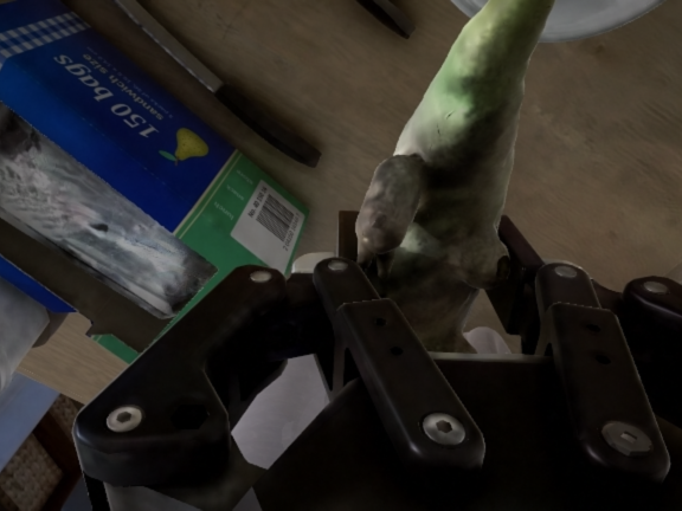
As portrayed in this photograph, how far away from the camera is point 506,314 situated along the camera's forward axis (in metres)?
0.144

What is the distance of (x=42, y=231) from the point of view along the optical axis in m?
0.292

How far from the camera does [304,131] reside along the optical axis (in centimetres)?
30.9

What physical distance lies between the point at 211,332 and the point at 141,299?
24.0 cm

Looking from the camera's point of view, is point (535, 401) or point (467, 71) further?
point (467, 71)

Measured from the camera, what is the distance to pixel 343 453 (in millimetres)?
77

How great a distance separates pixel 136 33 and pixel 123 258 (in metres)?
0.131

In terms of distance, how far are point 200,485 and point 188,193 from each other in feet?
0.652

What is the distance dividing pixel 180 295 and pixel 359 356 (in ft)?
0.766

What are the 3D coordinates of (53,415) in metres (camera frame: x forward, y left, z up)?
(1.728, 1.001, -0.560)

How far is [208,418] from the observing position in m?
0.078

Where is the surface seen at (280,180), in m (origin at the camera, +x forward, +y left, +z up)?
(0.328, 0.040, 0.049)

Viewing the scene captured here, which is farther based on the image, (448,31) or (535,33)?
(448,31)

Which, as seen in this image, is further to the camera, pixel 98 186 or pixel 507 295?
pixel 98 186

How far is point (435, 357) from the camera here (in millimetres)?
99

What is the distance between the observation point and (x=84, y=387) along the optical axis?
0.460m

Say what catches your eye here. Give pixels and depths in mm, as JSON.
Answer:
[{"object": "black long utensil", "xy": [252, 111], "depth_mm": 290}]

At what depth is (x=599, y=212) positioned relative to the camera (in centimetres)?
31.5
